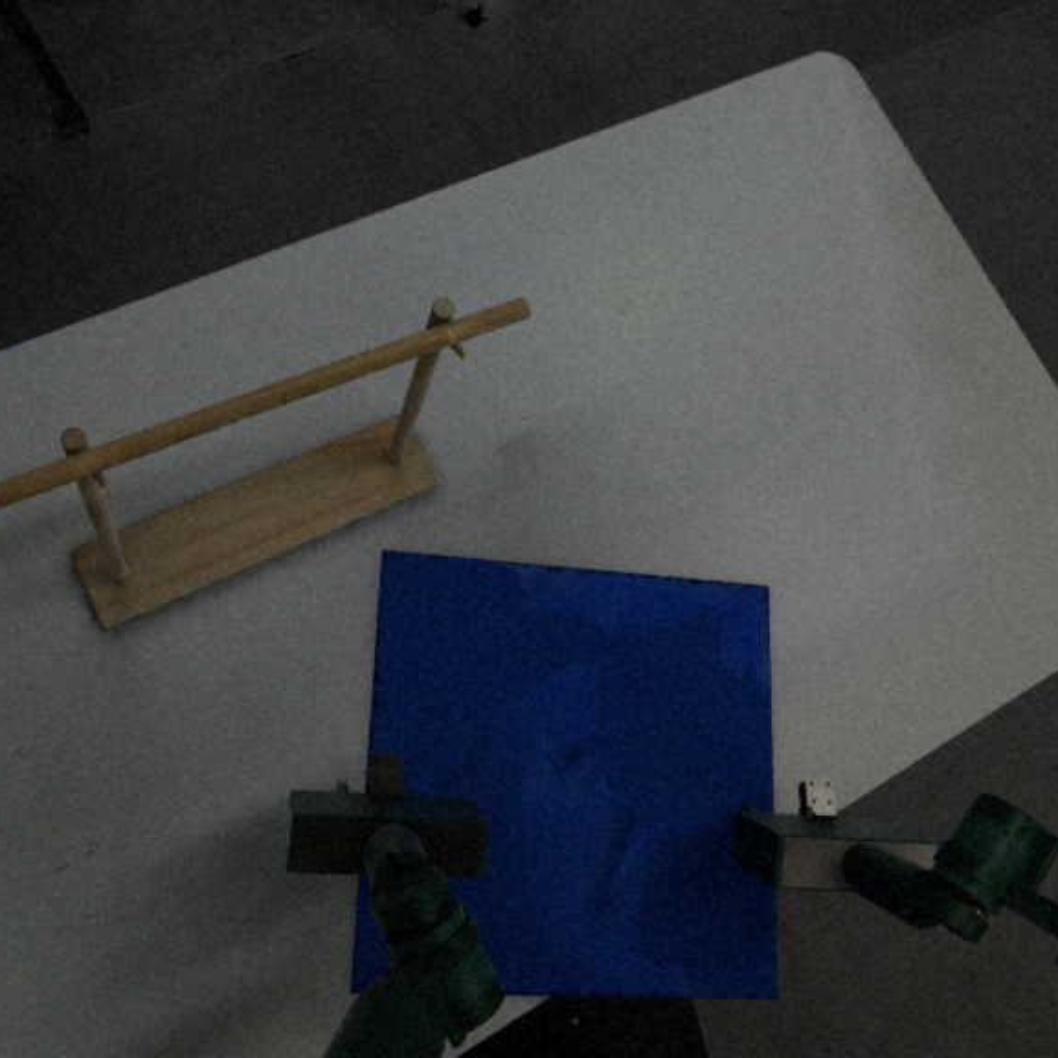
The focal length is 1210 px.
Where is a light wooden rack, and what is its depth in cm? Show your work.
Pixel: (166, 561)
Opposite edges: (75, 562), (414, 426)
Apparent span = √((414 − 75)² + (562 − 426)²) = 365 px
Real span ≈ 33.0 cm
Depth = focal length × real span ÷ apparent span = 1210 × 33.0 ÷ 365 = 109.4 cm
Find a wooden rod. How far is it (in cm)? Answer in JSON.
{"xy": [193, 419], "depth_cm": 76.6}
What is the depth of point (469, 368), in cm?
123.8
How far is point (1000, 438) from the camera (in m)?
1.368
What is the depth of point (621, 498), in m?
1.238
